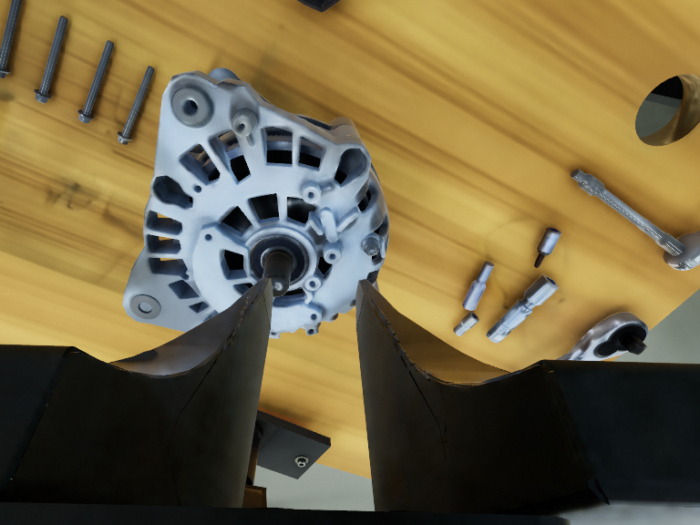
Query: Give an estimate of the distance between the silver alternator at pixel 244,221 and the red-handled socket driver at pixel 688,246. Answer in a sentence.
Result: In the real scene, the silver alternator at pixel 244,221 and the red-handled socket driver at pixel 688,246 are separated by 36.8 centimetres, point to point.
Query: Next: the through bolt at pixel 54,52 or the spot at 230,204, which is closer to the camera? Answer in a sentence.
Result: Of the two, the through bolt at pixel 54,52 and the spot at 230,204, the one nearest the camera is the spot at 230,204.
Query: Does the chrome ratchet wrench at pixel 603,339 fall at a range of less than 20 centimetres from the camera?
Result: No.
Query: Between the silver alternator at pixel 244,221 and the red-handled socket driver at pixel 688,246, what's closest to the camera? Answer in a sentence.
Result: Checking the silver alternator at pixel 244,221 against the red-handled socket driver at pixel 688,246, the one with less depth is the silver alternator.
